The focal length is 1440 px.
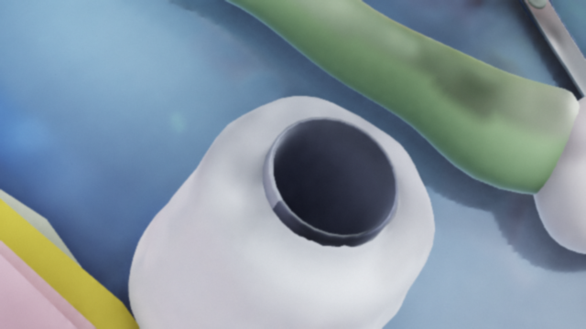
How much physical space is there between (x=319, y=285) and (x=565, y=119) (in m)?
0.146

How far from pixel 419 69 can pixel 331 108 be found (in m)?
0.087

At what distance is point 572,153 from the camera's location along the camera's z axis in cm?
49.2

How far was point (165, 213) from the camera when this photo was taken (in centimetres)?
43.4

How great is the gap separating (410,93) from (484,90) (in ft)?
0.084

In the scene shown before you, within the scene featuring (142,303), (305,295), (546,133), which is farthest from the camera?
(546,133)

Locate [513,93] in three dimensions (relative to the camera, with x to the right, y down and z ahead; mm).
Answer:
(76, -25, 498)

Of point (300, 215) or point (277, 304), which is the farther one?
point (300, 215)

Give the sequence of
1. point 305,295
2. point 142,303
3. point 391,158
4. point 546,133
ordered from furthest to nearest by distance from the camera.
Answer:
point 546,133 → point 142,303 → point 391,158 → point 305,295

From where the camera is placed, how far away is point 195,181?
41.1 cm

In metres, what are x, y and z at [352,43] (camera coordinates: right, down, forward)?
(0.021, -0.042, 0.502)

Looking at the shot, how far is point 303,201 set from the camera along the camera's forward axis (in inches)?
17.52

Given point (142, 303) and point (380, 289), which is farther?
point (142, 303)

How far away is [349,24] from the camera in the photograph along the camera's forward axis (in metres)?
0.503

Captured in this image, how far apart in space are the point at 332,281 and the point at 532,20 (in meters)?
0.219

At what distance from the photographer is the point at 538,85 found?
50.5cm

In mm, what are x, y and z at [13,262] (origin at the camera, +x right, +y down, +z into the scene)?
(-88, 31, 451)

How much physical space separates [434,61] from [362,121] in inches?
3.44

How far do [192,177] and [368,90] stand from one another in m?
0.109

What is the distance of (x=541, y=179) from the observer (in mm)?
501

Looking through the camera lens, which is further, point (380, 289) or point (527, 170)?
point (527, 170)

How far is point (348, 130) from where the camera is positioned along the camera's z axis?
1.345ft

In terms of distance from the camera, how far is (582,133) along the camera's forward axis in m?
0.493
